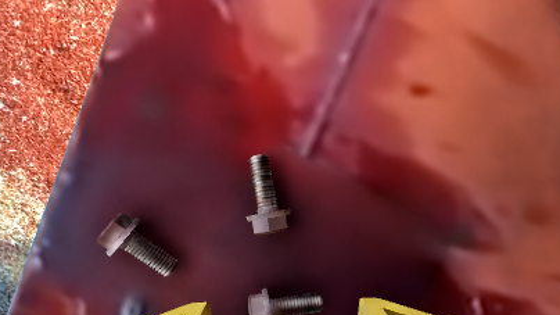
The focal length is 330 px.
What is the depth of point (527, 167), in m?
0.10
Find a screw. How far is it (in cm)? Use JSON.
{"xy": [111, 240], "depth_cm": 8.7}
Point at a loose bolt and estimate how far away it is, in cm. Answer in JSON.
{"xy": [269, 308], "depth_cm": 9.0}
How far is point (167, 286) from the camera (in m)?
0.10
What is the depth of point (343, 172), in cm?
9.5
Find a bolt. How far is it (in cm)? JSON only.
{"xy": [265, 193], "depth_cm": 8.9}
